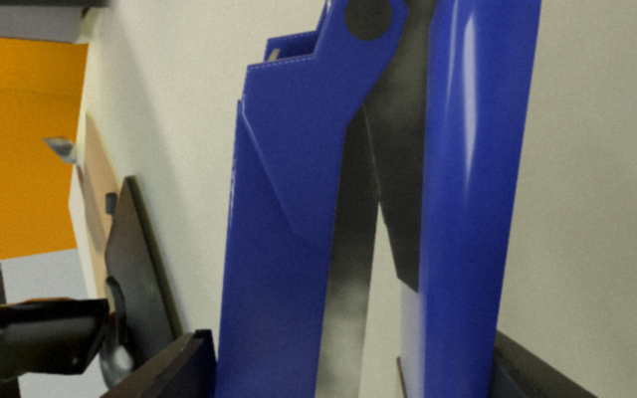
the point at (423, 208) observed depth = 70 mm
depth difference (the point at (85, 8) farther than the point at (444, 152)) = 421 mm
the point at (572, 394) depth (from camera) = 63 mm
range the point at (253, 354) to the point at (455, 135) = 50 mm
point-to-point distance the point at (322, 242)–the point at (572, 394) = 39 mm
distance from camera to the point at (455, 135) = 60 mm
